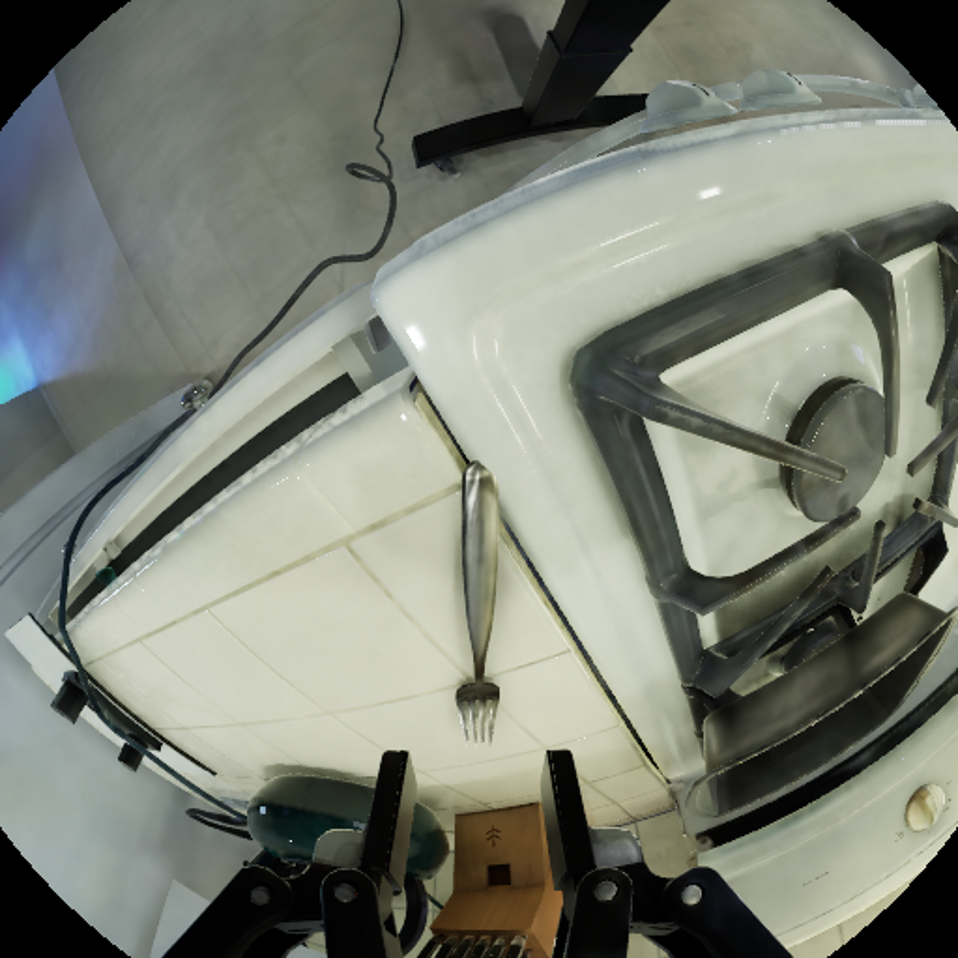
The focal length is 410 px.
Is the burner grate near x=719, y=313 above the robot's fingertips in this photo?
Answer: Yep.
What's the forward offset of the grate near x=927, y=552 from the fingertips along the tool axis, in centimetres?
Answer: 8.3 centimetres from the fingertips.
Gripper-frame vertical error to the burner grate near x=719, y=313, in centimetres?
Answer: You'd move 12.6 centimetres up.
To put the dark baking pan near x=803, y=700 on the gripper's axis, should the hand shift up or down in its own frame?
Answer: The gripper should go down.
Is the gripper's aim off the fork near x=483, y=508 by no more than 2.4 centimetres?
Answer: Nope
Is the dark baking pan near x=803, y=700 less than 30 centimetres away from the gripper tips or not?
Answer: Yep
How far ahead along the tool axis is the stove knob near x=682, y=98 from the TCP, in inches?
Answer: 4.1 inches in the pointing direction.
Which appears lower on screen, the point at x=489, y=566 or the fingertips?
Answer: In the photo, the fingertips appear lower than the point at x=489, y=566.
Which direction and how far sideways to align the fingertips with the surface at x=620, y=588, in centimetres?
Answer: 6.8 centimetres right, roughly.
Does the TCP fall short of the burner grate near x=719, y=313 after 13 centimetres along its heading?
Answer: Nope
